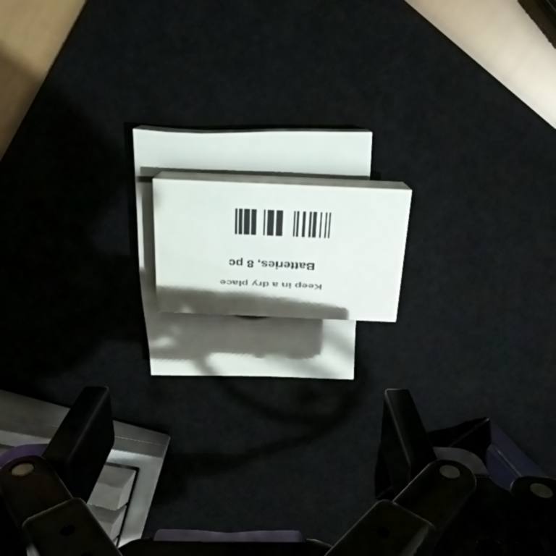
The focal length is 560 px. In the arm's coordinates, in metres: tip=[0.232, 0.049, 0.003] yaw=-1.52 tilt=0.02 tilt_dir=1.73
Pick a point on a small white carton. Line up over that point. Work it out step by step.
Small white carton: at (200, 226)
Where the gripper would land: (256, 342)
Error right in the picture ≈ -0.017 m
Error up in the picture ≈ 0.052 m
Picture right, in the arm's axes = (cos(yaw), sin(yaw)) = (cos(-1.52), sin(-1.52)) = (0.051, -0.999)
Picture up, in the arm's axes = (-sin(yaw), cos(yaw)) = (0.999, 0.051)
Move = error right × picture right + error up × picture up = -0.017 × (0.051, -0.999) + 0.052 × (0.999, 0.051) = (0.051, 0.020) m
Target = tip + move = (0.232, 0.049) + (0.051, 0.020) = (0.283, 0.069) m
Length of the move = √(0.051² + 0.020²) = 0.055 m
Lined up to begin with (within 0.02 m)? 0.055 ≥ 0.02, so no
